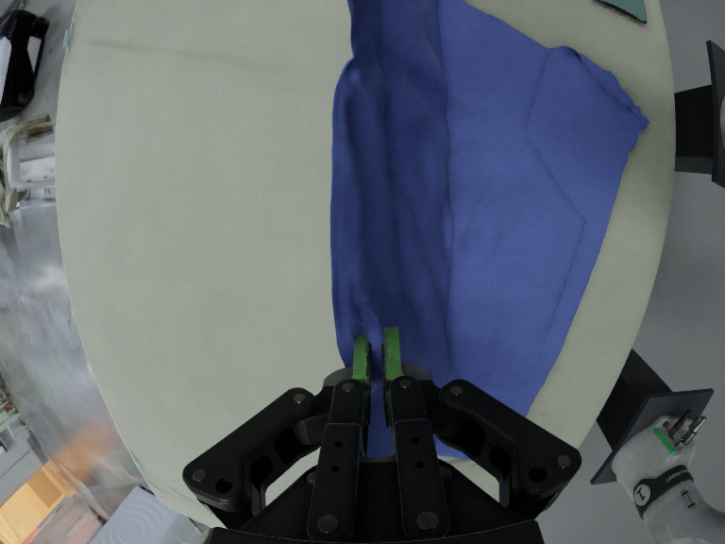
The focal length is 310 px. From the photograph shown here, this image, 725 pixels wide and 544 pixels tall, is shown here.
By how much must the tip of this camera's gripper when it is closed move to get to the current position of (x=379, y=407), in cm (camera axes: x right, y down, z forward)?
(0.5, 6.0, 5.5)

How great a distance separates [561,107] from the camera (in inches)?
11.18

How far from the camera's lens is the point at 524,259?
347 mm

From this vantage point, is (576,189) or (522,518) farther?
(576,189)

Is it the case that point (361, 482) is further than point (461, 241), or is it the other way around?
point (461, 241)

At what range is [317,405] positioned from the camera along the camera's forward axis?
11.3cm

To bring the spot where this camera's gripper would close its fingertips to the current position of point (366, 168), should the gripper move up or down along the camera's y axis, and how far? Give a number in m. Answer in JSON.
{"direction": "up", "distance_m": 0.098}

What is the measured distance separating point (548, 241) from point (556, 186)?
0.067 metres

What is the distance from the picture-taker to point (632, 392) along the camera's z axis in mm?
444

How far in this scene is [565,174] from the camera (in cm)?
30.6

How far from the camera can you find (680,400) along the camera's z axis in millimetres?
338

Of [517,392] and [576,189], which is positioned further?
[517,392]

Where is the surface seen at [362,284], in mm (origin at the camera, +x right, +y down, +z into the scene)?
(0, 6, 157)

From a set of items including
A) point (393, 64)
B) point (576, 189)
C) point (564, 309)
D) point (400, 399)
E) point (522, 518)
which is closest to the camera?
point (522, 518)

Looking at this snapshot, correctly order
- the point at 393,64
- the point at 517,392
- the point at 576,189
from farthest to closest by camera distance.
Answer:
1. the point at 517,392
2. the point at 576,189
3. the point at 393,64

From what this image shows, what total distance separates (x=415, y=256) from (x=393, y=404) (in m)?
0.178

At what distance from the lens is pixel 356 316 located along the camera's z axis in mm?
148

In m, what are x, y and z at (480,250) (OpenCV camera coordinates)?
(0.139, -0.025, 0.351)

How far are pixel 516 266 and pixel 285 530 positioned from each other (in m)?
0.364

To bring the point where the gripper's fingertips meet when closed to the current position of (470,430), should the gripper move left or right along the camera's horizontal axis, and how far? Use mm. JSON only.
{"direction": "right", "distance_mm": 36}

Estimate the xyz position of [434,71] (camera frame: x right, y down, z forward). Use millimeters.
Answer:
(72, -201, 266)

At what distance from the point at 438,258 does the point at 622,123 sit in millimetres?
306

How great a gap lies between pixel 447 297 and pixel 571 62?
13.45 inches

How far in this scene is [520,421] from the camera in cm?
8.8

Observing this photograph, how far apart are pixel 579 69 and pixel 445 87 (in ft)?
0.596

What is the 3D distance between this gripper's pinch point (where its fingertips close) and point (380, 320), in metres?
0.034

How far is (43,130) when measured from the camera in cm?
71.5
